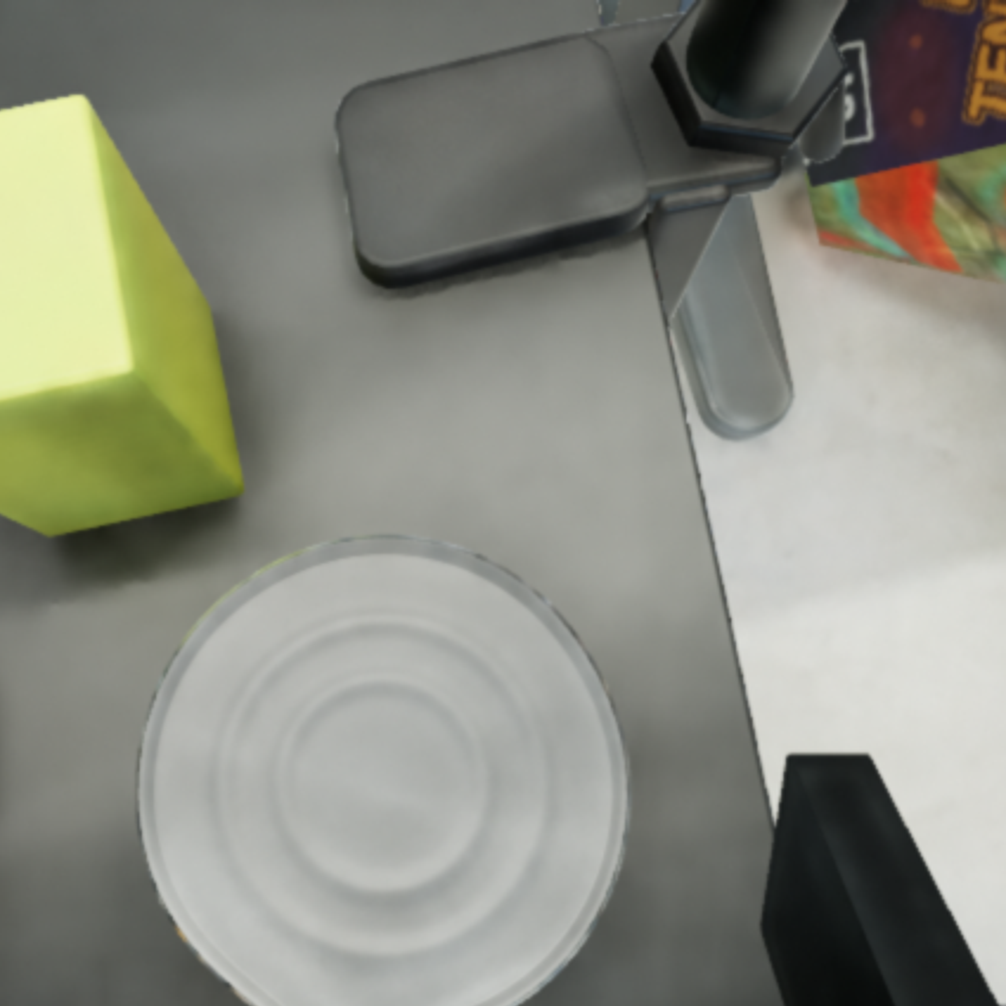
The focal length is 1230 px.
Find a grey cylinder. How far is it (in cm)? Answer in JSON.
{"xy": [351, 708], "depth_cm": 10.9}
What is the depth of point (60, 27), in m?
0.189
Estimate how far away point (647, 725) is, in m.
0.169
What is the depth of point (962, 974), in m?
0.085
